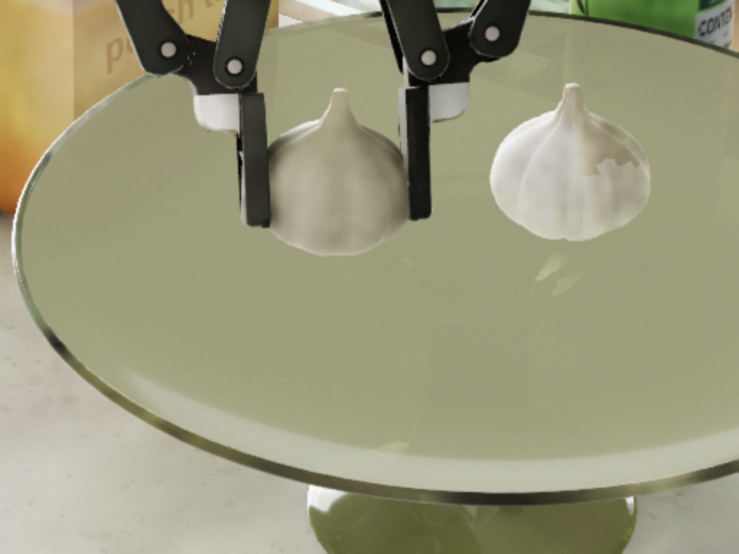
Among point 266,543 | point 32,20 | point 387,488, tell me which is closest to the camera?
point 387,488

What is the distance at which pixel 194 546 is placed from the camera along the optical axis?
0.86 m

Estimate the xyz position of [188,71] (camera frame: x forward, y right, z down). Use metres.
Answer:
(0.697, -0.051, -0.057)

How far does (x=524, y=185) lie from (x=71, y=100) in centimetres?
25.3

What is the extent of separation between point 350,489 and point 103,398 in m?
0.26

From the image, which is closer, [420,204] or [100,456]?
[420,204]

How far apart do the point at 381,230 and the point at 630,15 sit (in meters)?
0.28

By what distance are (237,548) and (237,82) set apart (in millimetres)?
218

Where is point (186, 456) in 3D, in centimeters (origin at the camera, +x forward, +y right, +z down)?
(90.0, -6.6, 6.5)

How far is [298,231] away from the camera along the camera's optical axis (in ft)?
2.29

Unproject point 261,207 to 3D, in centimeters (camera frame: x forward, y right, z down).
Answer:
(69.8, -3.0, -2.0)

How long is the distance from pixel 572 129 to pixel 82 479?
0.730 feet

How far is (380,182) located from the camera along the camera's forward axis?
69.5 centimetres

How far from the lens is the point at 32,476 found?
2.916 feet

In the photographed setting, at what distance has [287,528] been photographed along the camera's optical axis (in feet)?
2.84

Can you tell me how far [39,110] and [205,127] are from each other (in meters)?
0.31

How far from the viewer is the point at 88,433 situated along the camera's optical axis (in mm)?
911

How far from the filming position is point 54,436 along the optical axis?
0.91m

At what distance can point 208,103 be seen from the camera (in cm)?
69.8

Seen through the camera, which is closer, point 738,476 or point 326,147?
point 326,147

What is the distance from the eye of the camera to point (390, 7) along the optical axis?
27.45 inches

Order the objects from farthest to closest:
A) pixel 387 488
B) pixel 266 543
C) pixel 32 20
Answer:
1. pixel 32 20
2. pixel 266 543
3. pixel 387 488

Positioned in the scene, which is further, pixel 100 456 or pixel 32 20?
pixel 32 20
